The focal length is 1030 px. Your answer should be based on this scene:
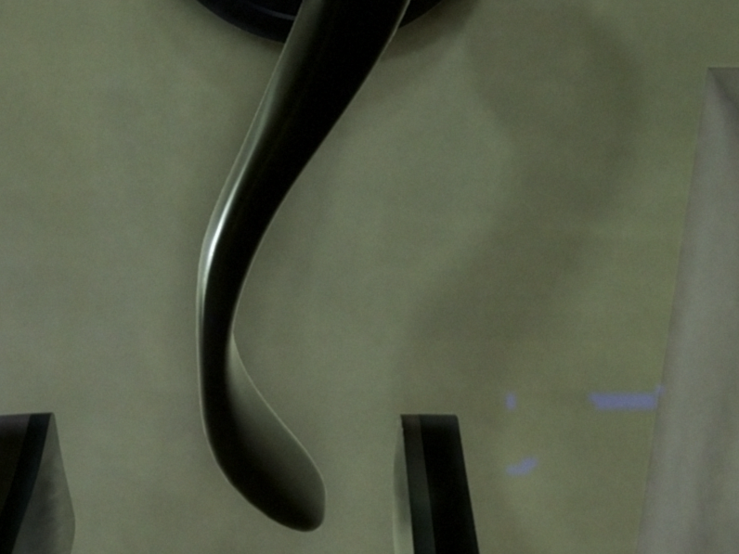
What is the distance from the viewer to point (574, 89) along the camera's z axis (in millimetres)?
193

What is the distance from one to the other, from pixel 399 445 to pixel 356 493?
105mm

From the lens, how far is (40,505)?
113mm

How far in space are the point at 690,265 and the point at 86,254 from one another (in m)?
0.120

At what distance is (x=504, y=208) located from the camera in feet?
0.658

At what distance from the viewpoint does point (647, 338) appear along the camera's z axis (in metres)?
0.213

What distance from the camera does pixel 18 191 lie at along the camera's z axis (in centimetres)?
19.4

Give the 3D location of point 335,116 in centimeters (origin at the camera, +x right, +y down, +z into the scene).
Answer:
(-0.5, -2.1, 13.7)

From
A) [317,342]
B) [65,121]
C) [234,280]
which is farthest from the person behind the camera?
[317,342]

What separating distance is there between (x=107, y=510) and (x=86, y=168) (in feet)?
0.254

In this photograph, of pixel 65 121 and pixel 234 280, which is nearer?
pixel 234 280

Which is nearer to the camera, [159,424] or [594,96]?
[594,96]

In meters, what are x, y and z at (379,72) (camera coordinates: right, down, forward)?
(0.002, -0.037, 0.189)

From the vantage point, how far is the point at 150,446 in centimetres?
21.7

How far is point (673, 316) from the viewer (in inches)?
8.34

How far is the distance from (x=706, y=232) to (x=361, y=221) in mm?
69

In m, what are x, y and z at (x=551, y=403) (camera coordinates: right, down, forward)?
(0.038, 0.026, 0.218)

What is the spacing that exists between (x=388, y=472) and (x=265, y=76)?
0.291 feet

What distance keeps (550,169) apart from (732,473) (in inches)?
3.55

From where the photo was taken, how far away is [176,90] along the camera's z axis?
188 mm

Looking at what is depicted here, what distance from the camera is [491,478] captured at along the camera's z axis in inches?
8.82

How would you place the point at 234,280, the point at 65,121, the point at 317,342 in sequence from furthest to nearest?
the point at 317,342
the point at 65,121
the point at 234,280
